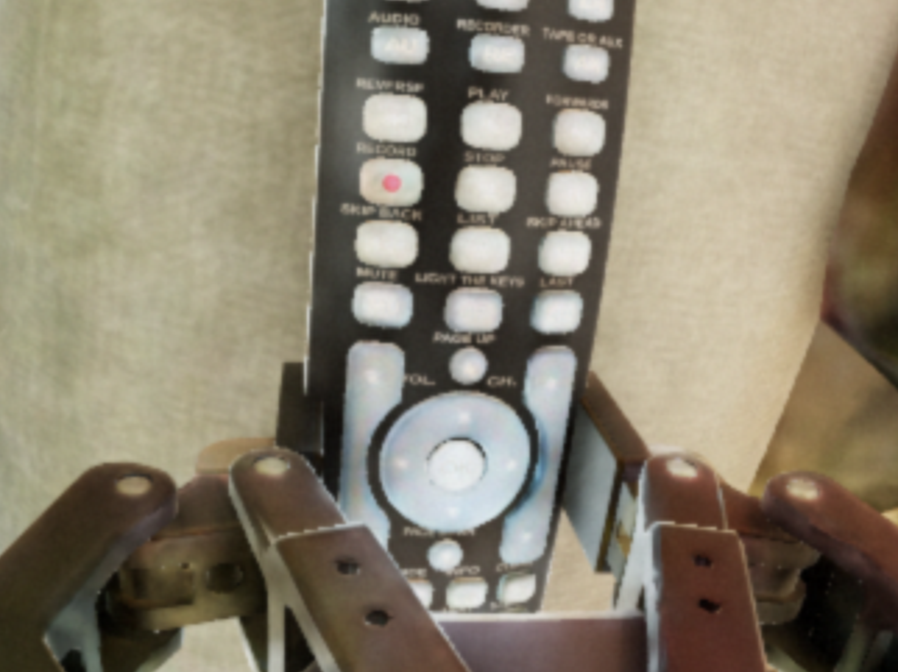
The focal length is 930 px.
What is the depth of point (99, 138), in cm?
20.2
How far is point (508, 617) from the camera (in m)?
0.101
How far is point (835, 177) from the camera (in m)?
0.216
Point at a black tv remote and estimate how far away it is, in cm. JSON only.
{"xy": [528, 6], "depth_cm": 13.0}
